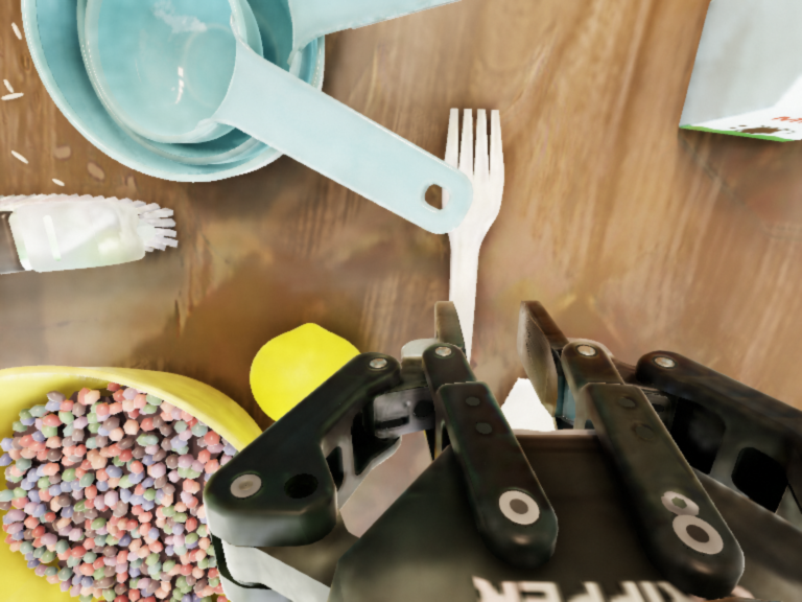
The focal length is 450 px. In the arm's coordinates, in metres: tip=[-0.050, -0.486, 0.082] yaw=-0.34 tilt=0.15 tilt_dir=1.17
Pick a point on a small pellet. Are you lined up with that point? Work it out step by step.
Small pellet: at (27, 431)
Spot straight below the gripper: (466, 293)
Gap right in the image ≈ -0.205 m
Gap up in the image ≈ -0.060 m
Image right, in the arm's axes = (cos(yaw), sin(yaw)) = (cos(-0.34), sin(-0.34)) = (0.943, -0.333)
Image up, in the arm's axes = (-sin(yaw), cos(yaw)) = (0.333, 0.943)
Move = gap right × image right + gap up × image up = -0.205 × (0.943, -0.333) + (-0.060) × (0.333, 0.943) = (-0.213, 0.012) m
Goal = tip + move = (-0.050, -0.486) + (-0.213, 0.012) = (-0.263, -0.474) m
Distance to move = √((-0.213)² + 0.012²) = 0.213 m
Lined up (within 0.02 m)? 0.213 ≥ 0.02, so no
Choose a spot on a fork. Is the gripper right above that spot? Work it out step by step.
Fork: at (488, 186)
Spot straight below the gripper: (466, 293)
Gap right in the image ≈ 0.006 m
Gap up in the image ≈ 0.050 m
Image right, in the arm's axes = (cos(yaw), sin(yaw)) = (cos(-0.34), sin(-0.34)) = (0.943, -0.333)
Image up, in the arm's axes = (-sin(yaw), cos(yaw)) = (0.333, 0.943)
Move = gap right × image right + gap up × image up = 0.006 × (0.943, -0.333) + 0.050 × (0.333, 0.943) = (0.022, 0.045) m
Goal = tip + move = (-0.050, -0.486) + (0.022, 0.045) = (-0.028, -0.441) m
Distance to move = √(0.022² + 0.045²) = 0.050 m
Lined up (within 0.02 m)? 0.050 ≥ 0.02, so no
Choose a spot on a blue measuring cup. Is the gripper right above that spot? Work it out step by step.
Blue measuring cup: at (169, 43)
Spot straight below the gripper: (466, 293)
Gap right in the image ≈ -0.120 m
Gap up in the image ≈ 0.104 m
Image right, in the arm's axes = (cos(yaw), sin(yaw)) = (cos(-0.34), sin(-0.34)) = (0.943, -0.333)
Image up, in the arm's axes = (-sin(yaw), cos(yaw)) = (0.333, 0.943)
Move = gap right × image right + gap up × image up = -0.120 × (0.943, -0.333) + 0.104 × (0.333, 0.943) = (-0.079, 0.138) m
Goal = tip + move = (-0.050, -0.486) + (-0.079, 0.138) = (-0.129, -0.348) m
Distance to move = √((-0.079)² + 0.138²) = 0.159 m
Lined up (within 0.02 m)? 0.159 ≥ 0.02, so no
